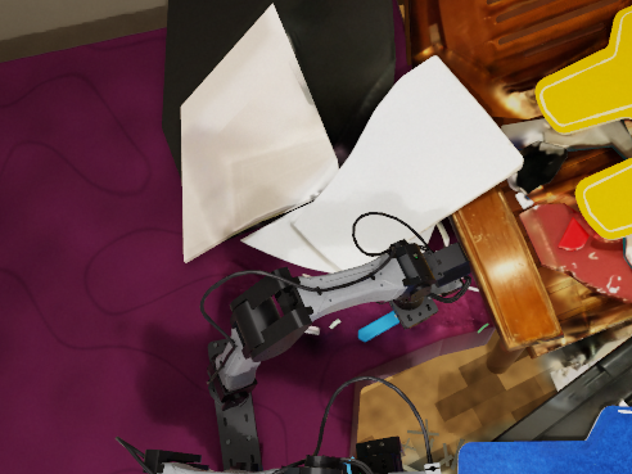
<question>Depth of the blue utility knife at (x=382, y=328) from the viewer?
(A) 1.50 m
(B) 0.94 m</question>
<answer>(A) 1.50 m</answer>
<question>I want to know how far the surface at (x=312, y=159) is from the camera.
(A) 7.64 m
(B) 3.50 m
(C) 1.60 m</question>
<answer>(C) 1.60 m</answer>
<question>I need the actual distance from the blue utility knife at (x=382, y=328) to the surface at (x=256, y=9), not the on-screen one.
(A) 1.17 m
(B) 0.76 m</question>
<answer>(B) 0.76 m</answer>
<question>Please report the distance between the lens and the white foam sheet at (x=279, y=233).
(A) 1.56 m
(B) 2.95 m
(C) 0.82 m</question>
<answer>(A) 1.56 m</answer>
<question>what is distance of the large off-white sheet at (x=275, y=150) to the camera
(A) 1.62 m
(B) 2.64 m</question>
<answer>(A) 1.62 m</answer>
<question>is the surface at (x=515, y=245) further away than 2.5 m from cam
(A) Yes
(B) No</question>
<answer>(B) No</answer>
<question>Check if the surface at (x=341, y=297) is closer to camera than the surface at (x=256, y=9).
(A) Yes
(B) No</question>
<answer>(A) Yes</answer>
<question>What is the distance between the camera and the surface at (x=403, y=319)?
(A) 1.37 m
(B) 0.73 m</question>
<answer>(A) 1.37 m</answer>
